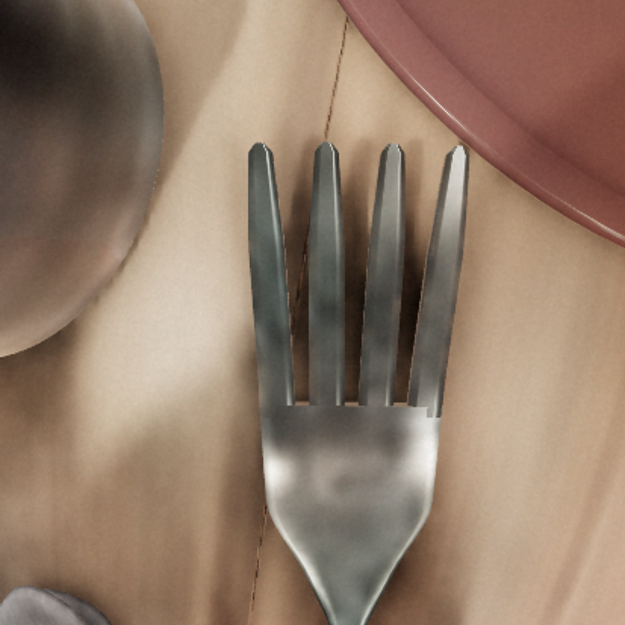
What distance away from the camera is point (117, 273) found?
0.090m

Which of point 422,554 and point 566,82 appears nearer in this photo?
point 566,82

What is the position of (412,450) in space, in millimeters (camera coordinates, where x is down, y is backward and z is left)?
(22, -90, -16)

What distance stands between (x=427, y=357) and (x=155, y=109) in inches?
2.16

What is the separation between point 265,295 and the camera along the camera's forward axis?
0.078 metres

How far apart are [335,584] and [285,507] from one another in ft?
0.052

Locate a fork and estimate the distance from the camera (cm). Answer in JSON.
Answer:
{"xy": [347, 486], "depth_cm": 9.1}

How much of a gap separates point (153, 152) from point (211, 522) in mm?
62

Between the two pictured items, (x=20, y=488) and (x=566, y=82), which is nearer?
(x=566, y=82)

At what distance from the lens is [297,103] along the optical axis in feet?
0.281

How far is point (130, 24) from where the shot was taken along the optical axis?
76mm

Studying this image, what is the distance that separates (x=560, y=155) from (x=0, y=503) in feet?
0.383

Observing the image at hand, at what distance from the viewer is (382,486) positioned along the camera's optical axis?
0.091 m

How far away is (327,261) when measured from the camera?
74 mm

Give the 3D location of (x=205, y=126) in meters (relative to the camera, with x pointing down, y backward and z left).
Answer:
(-0.029, -0.087, 0.017)

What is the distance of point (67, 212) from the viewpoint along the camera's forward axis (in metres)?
0.066

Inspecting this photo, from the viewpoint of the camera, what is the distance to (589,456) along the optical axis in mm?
92
